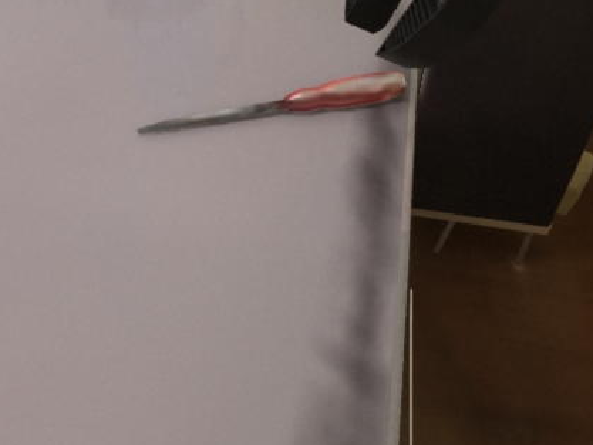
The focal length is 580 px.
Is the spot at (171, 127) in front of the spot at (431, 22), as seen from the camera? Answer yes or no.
no
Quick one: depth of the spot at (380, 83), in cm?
37.3 centimetres or so.
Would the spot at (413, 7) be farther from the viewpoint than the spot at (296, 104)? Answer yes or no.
no
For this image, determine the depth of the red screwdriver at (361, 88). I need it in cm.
Approximately 37.1 centimetres.
